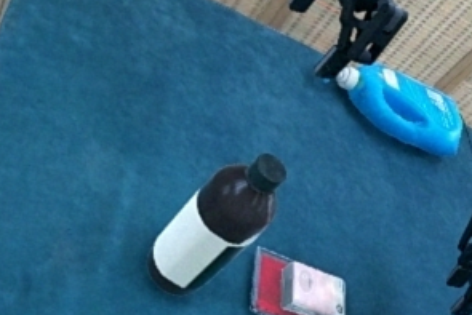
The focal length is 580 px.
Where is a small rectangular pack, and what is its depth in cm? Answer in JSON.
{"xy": [304, 290], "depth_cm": 65.4}
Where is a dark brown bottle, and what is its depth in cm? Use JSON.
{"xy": [200, 223], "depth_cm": 50.8}
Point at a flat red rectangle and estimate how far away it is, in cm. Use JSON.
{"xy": [271, 282], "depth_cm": 66.5}
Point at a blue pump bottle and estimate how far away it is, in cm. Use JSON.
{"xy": [424, 120], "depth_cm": 97.1}
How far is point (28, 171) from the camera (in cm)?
58.2
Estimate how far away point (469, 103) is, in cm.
152.9
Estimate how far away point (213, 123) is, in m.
0.769
